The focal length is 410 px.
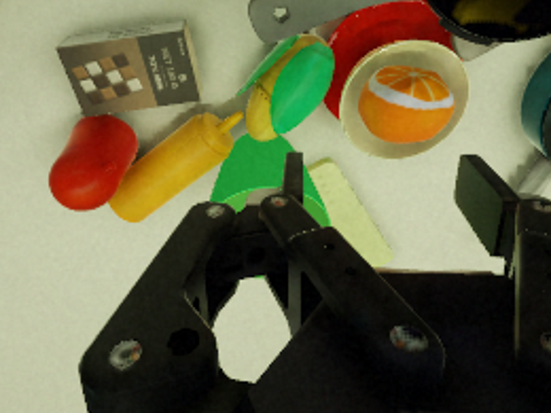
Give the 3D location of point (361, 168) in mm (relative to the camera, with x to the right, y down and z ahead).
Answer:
(70, -39, 324)

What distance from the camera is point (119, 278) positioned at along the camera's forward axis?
0.390 meters

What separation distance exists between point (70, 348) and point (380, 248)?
0.325m

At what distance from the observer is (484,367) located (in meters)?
0.079

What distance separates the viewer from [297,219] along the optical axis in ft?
0.373

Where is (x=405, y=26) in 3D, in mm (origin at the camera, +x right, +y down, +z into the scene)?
(86, -121, 240)

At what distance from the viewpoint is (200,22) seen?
0.233m

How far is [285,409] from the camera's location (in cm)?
7.4

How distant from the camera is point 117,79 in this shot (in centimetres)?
23.5

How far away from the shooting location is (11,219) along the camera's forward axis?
333 mm

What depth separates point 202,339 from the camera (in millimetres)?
82

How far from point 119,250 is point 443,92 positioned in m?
0.287

